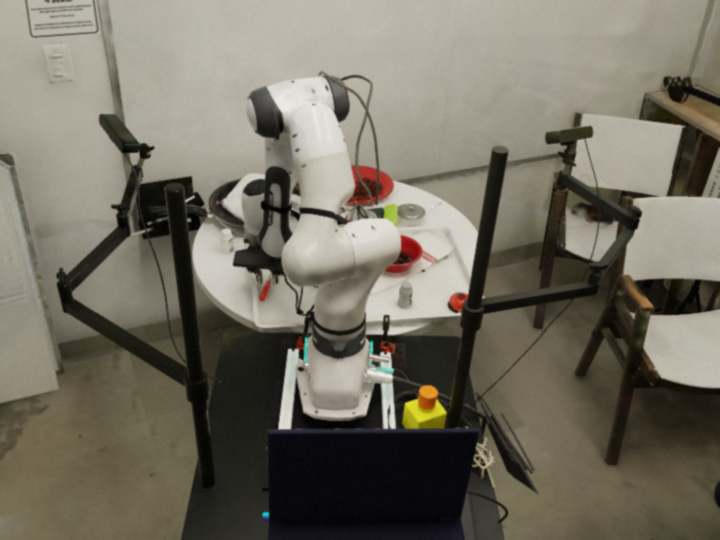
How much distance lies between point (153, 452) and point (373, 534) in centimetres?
149.4

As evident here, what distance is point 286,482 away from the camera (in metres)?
1.210

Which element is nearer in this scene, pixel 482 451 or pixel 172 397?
pixel 482 451

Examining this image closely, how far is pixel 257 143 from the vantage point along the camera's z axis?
8.773ft

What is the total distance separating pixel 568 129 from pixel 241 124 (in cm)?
128.0

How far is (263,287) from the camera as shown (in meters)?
2.124

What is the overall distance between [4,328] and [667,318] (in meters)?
2.330

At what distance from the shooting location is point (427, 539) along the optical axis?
4.160ft

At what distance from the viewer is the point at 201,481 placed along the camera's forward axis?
1.502 m

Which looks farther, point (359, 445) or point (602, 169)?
point (602, 169)

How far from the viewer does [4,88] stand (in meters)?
2.245

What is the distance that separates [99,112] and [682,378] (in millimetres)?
2039

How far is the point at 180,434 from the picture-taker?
8.632 feet

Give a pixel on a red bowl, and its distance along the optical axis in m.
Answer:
(412, 252), 2.262 m

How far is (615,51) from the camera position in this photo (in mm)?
3086

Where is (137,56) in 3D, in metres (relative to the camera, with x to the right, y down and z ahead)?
(-0.695, -0.665, 2.339)

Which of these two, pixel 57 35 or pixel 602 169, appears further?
pixel 602 169

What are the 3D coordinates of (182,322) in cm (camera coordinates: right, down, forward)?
(-29.5, 8.6, 124.4)
